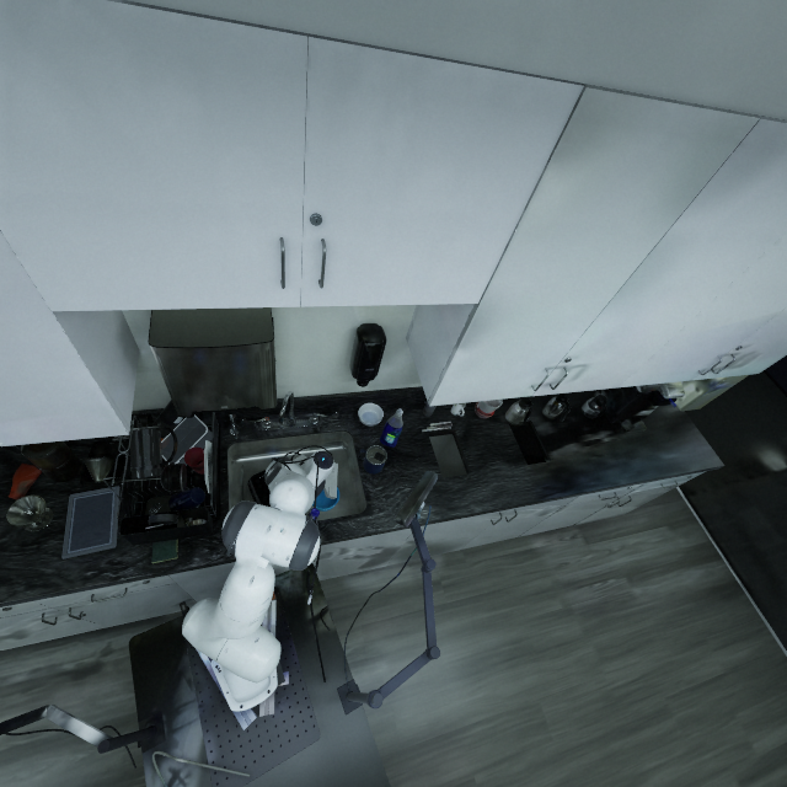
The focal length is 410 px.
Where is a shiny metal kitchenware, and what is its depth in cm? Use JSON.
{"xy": [36, 517], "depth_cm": 139.6}
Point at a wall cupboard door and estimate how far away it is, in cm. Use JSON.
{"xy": [542, 277], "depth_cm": 105.4}
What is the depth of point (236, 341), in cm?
117.5
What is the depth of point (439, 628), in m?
2.26
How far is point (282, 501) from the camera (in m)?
0.95
